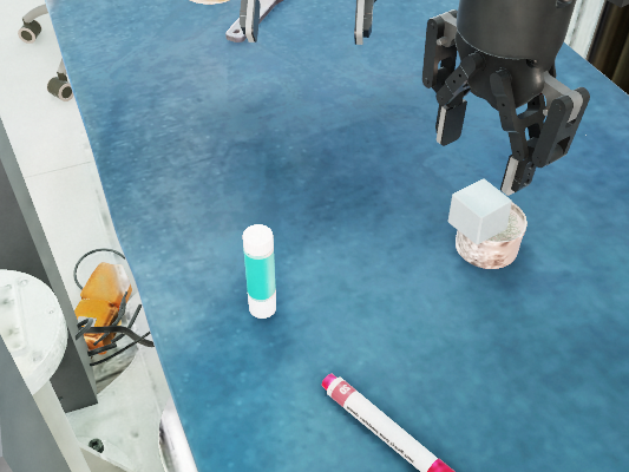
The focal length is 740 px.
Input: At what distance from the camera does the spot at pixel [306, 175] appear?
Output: The camera is 770 mm from the spot at pixel [306, 175].
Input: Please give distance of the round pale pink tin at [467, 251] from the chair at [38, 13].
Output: 1963 mm or so.
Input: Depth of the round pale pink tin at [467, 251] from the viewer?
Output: 678 mm.
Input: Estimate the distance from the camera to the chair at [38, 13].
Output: Roughly 2232 mm.
